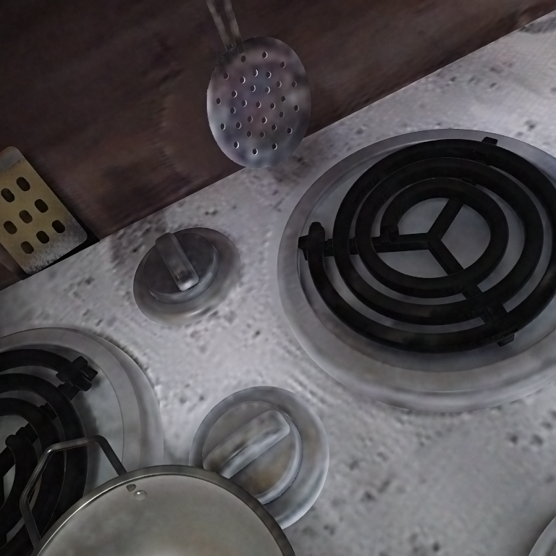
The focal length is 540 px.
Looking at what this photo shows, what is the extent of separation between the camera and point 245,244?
0.855 ft

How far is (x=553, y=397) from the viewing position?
0.187 m

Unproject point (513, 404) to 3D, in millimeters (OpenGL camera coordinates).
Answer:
(83, -45, -190)

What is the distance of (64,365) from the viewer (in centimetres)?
22.6

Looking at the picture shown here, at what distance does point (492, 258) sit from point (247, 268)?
10.8cm

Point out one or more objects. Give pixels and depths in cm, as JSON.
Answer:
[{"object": "hanging metal skimmer", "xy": [224, 141], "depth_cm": 19.1}, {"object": "hanging slotted spatula", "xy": [28, 263], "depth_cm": 20.6}, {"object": "stove knob", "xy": [182, 256], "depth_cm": 23.9}]

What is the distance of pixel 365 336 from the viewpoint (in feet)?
0.663

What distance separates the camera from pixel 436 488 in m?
0.182

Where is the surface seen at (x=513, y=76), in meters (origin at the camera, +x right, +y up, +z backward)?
(0.120, 0.103, -0.274)

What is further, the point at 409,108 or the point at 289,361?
the point at 409,108

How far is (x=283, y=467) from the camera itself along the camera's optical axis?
0.186 meters

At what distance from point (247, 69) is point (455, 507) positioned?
0.165 meters

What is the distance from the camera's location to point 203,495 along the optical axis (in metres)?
0.177

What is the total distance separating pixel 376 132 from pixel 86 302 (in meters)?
0.171

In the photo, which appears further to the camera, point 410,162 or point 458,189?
point 410,162

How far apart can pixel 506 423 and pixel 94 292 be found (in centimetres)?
19.5

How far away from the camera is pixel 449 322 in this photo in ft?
0.647

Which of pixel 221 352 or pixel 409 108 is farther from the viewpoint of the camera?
pixel 409 108
